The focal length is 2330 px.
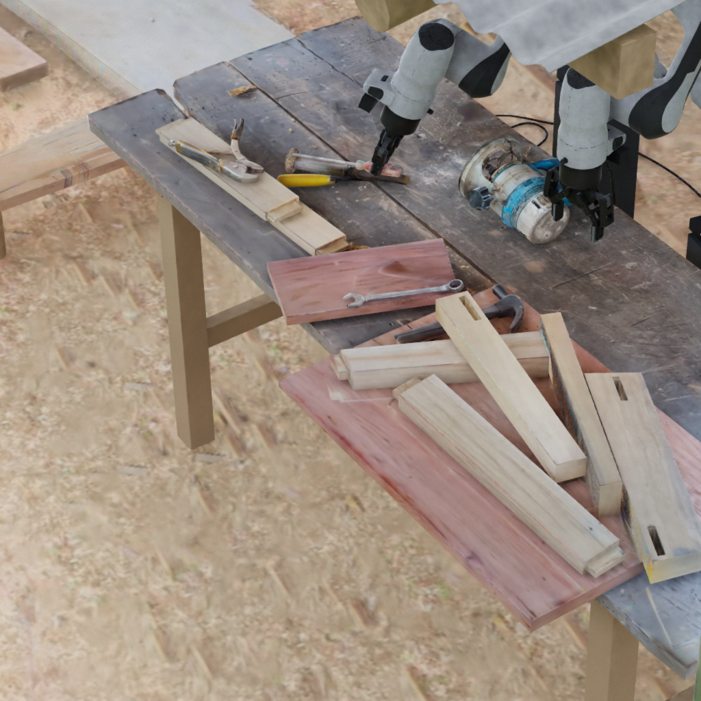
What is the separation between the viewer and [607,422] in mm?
4084

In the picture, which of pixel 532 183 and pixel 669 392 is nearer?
pixel 669 392

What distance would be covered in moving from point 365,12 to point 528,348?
1.72m

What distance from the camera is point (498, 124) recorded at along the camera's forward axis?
4954 mm

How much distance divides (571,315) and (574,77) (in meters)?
0.59

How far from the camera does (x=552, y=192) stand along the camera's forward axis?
422.8 centimetres

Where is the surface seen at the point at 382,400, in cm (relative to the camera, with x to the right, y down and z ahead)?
(5.8, 9.1, 422.4)

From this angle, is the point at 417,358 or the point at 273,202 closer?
the point at 417,358

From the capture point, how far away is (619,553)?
12.682ft

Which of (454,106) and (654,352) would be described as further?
(454,106)

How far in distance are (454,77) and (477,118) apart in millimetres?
560

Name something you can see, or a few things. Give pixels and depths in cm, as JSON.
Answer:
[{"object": "small red wood board", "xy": [382, 266], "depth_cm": 451.6}, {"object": "large red wood board", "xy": [520, 556], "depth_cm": 389.8}]

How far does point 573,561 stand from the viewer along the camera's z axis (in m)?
3.87

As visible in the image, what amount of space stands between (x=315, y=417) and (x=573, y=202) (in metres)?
0.60

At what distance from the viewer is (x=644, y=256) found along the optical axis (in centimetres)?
458.5

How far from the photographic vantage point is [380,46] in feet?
17.08

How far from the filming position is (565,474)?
401.7 cm

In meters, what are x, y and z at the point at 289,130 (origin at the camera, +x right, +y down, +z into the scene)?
(-0.129, -0.467, 4.941)
